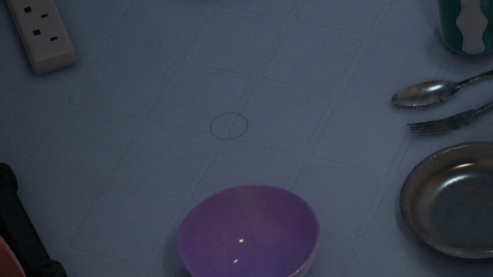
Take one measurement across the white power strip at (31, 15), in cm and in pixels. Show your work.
True size ≈ 5.4 cm
Opposite edges: (15, 22), (56, 6)
Apparent size = √((56 − 15)² + (22 − 6)²) = 44 px
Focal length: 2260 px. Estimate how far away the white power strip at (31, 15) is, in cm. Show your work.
Distance from the camera = focal length × true size ÷ apparent size = 2260 × 5.4 ÷ 44 = 277.4 cm
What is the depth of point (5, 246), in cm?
229.4
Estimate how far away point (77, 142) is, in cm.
260.3
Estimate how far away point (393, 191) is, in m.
2.50
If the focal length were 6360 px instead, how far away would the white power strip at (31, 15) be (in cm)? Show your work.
Distance from the camera = focal length × true size ÷ apparent size = 6360 × 5.4 ÷ 44 = 780.5 cm
